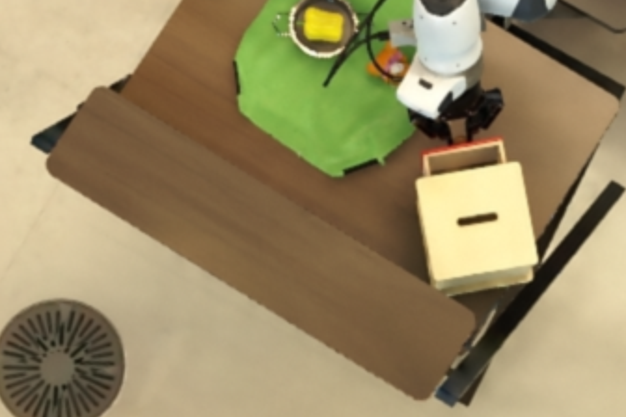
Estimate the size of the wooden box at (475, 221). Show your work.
True span ≈ 22.1 cm
Edge pixels: (460, 136), (487, 288)
Apparent span = √((487 - 460)² + (288 - 136)²) = 154 px
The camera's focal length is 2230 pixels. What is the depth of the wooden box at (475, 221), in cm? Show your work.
Depth = focal length · true span / apparent span = 2230 · 22.1 / 154 = 320.0 cm
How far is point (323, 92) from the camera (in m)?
3.248
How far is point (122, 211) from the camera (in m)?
3.093
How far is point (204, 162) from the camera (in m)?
3.103
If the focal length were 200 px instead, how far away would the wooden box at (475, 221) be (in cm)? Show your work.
Depth = focal length · true span / apparent span = 200 · 22.1 / 154 = 28.7 cm
